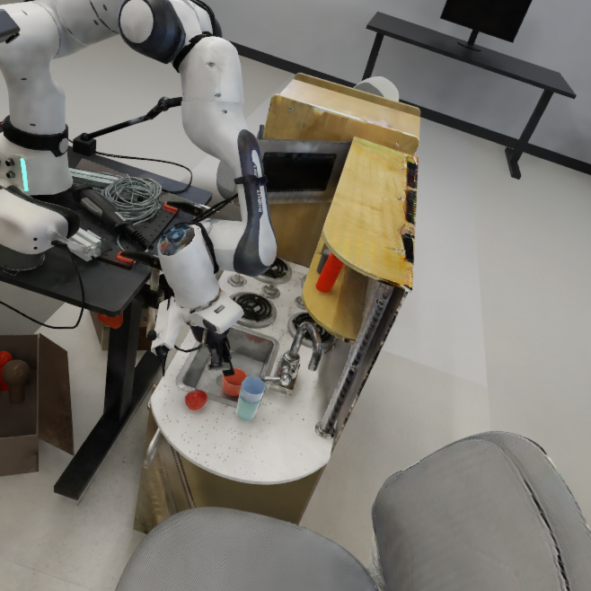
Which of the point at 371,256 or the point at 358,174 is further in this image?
the point at 358,174

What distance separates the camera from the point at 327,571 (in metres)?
1.058

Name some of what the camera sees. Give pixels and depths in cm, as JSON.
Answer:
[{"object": "faucet", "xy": [293, 352], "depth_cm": 123.7}, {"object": "red bottle", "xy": [332, 266], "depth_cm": 113.2}, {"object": "white rounded equipment", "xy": [56, 223], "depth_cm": 109.9}, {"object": "blue cup", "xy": [254, 392], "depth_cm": 117.1}, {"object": "coiled grey cable", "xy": [128, 207], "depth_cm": 136.7}]

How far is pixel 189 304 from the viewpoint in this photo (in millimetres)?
1037

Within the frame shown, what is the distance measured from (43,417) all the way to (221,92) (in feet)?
3.443

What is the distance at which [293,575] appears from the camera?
3.399 feet

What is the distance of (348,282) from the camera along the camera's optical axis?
4.026ft

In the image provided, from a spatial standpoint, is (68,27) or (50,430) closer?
(68,27)

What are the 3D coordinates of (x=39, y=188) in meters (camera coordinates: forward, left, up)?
(1.285, 0.575, 0.241)

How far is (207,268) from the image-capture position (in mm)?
1015

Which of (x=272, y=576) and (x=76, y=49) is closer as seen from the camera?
(x=272, y=576)

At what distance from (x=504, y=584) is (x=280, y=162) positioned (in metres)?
0.984

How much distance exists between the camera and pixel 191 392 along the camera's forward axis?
115.2 cm

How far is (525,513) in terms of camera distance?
0.784 meters

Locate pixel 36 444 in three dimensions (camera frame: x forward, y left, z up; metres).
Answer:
(1.506, 0.678, -0.389)

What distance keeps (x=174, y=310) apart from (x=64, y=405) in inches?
29.94

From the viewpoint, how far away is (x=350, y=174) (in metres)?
1.244

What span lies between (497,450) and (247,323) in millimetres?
708
